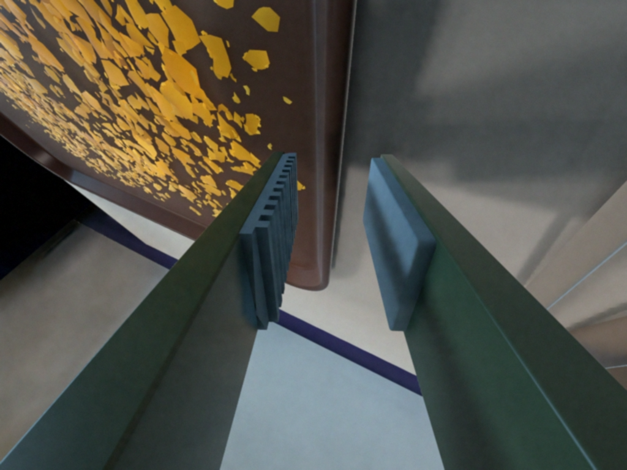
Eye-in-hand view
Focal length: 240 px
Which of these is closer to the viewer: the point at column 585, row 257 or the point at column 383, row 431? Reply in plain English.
In this photo, of the point at column 585, row 257 and the point at column 383, row 431, the one closer to the camera is the point at column 585, row 257.
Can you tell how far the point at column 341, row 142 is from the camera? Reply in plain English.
The camera is separated from the point at column 341, row 142 by 77 millimetres.
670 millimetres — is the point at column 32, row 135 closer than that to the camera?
Yes.
